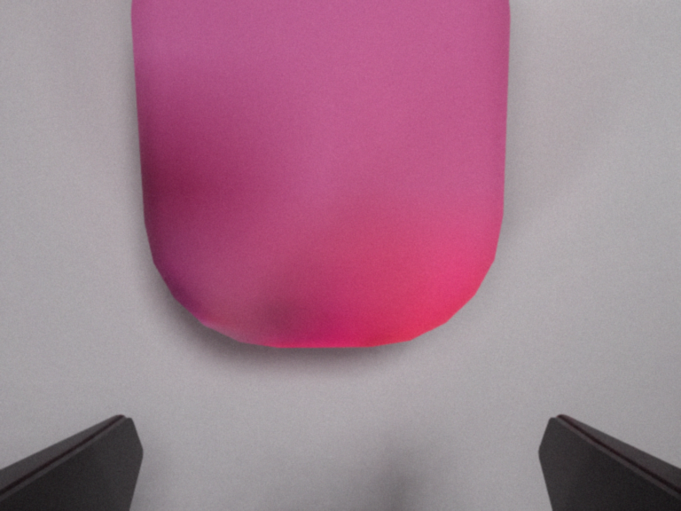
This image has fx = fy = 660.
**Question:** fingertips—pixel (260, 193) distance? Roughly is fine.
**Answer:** From the fingertips, the distance to pixel (260, 193) comes to 5 cm.

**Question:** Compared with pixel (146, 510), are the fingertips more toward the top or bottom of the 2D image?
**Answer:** The fingertips are closer to the top edge than pixel (146, 510).

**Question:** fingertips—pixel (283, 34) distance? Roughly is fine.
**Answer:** From the fingertips, the distance to pixel (283, 34) comes to 7 cm.

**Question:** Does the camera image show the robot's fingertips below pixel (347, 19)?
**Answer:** Yes.

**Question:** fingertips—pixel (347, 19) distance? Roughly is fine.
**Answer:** From the fingertips, the distance to pixel (347, 19) comes to 8 cm.

